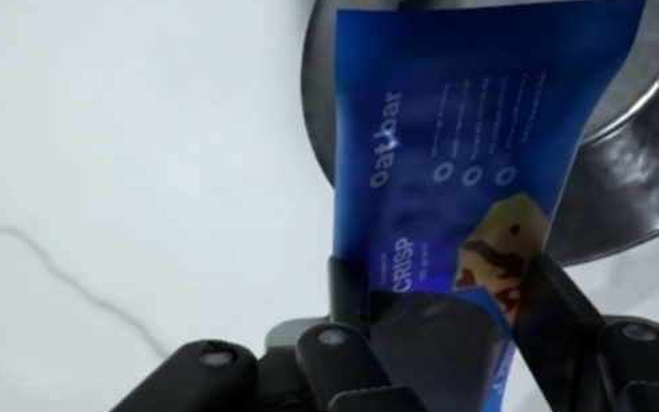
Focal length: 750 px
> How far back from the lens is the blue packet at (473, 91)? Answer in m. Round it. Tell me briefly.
0.13 m from the camera.
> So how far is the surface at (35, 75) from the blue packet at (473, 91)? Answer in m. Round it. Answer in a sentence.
It's about 0.14 m.
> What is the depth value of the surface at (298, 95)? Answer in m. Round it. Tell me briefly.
Approximately 0.22 m.
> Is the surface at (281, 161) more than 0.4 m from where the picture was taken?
no
